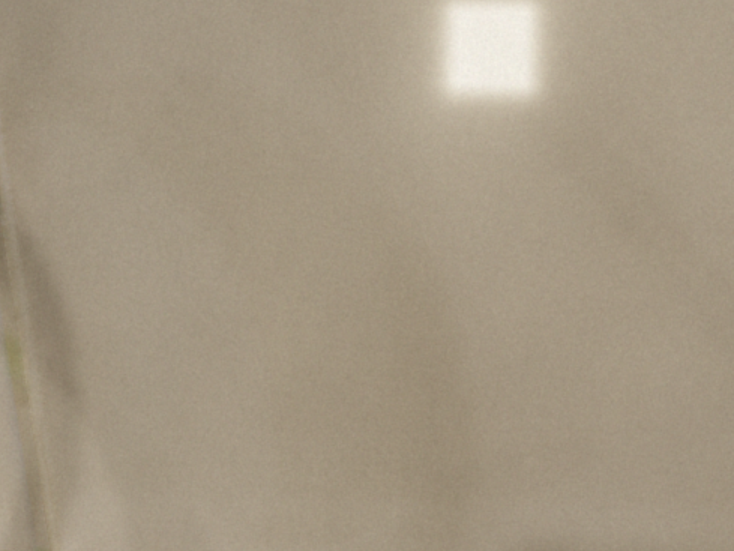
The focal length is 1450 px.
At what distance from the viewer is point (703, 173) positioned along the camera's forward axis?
120mm

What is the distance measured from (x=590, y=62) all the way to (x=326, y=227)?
0.030 m

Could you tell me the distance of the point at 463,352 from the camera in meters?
0.133

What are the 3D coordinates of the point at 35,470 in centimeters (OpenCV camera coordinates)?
(-3.5, 2.1, 15.8)

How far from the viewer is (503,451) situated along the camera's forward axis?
0.133 m

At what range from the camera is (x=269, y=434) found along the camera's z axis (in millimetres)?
144

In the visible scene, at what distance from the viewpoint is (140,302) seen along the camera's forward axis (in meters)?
0.147

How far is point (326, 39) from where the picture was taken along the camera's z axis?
0.133 m

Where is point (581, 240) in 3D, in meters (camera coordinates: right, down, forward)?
(0.019, -0.003, 0.126)

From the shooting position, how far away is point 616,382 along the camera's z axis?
127mm

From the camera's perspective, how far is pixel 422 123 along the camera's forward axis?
130mm

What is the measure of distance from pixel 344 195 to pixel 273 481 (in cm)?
3.0

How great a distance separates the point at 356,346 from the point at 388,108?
0.075ft

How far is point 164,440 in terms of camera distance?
149mm

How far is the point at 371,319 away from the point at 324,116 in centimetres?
1.9

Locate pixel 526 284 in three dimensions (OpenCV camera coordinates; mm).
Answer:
(14, 1, 129)
